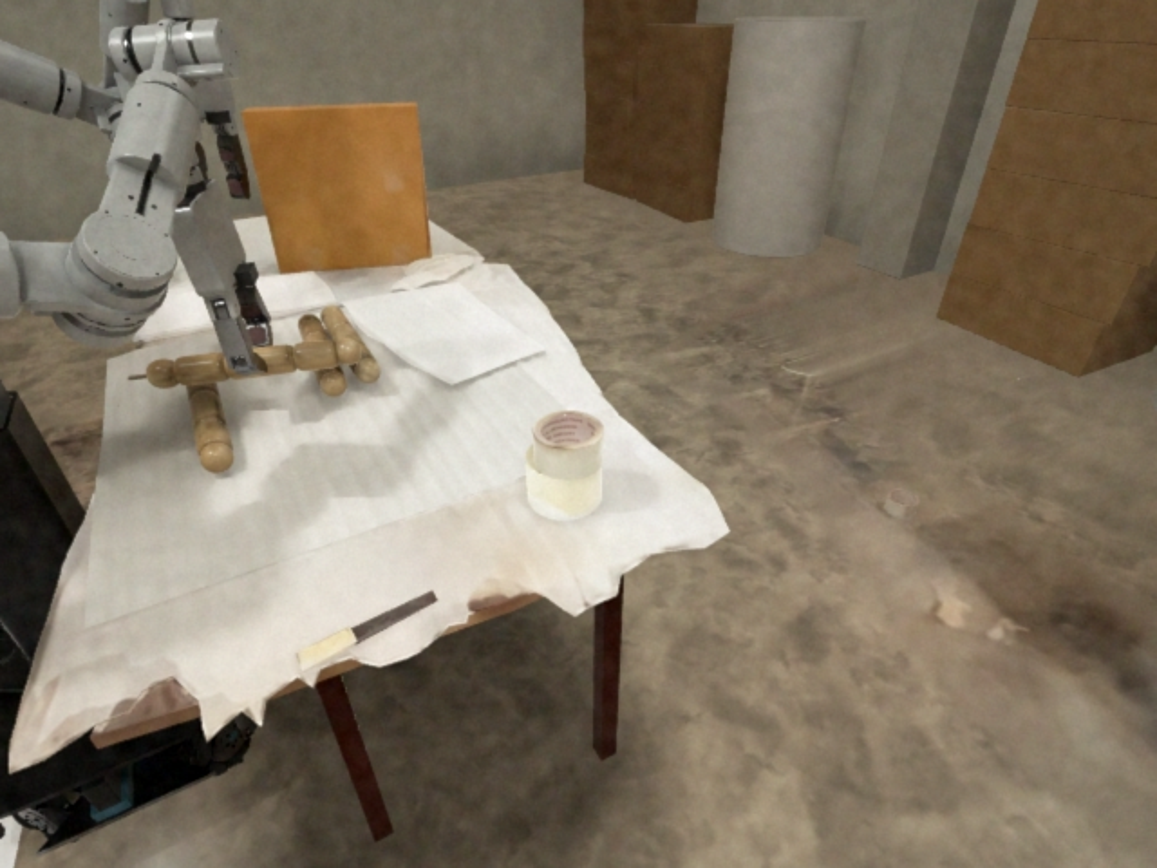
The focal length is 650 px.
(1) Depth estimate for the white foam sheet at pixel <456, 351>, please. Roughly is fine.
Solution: 127 centimeters
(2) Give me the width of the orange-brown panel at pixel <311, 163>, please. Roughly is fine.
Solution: 39 centimeters
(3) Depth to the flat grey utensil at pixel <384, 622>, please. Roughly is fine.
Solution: 73 centimeters
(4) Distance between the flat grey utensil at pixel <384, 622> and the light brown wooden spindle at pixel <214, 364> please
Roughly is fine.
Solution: 57 centimeters
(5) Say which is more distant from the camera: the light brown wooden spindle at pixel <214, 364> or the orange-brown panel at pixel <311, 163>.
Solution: The orange-brown panel
